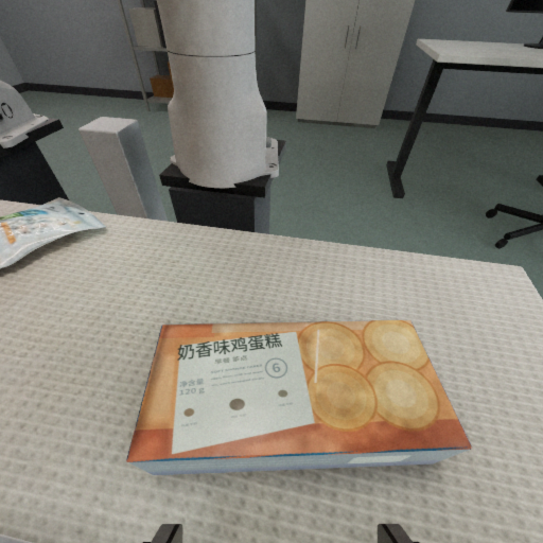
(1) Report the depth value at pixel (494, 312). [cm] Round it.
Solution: 27 cm.
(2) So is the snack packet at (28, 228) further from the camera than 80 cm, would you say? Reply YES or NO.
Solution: NO.
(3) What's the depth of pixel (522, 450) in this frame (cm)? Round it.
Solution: 17 cm.
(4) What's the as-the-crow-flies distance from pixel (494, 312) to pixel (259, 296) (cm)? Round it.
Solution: 24 cm.
